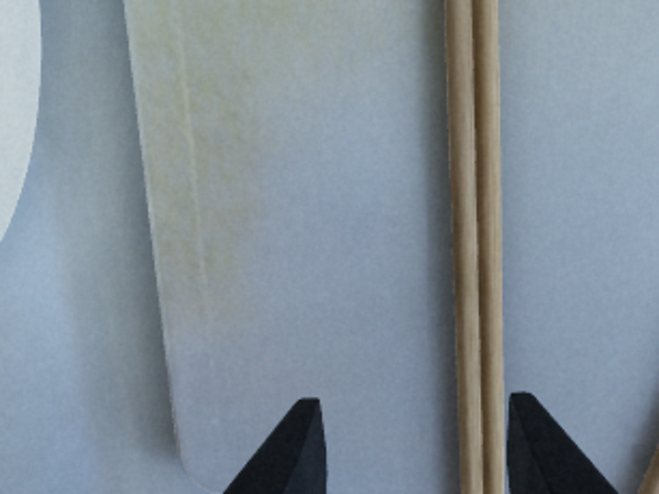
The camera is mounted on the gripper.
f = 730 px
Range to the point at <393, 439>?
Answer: 225 mm
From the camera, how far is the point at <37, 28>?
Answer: 184 mm
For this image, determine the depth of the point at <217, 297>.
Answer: 213 mm
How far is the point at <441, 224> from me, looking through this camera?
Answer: 197 mm
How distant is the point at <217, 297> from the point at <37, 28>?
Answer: 83 mm
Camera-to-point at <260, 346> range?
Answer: 217 mm
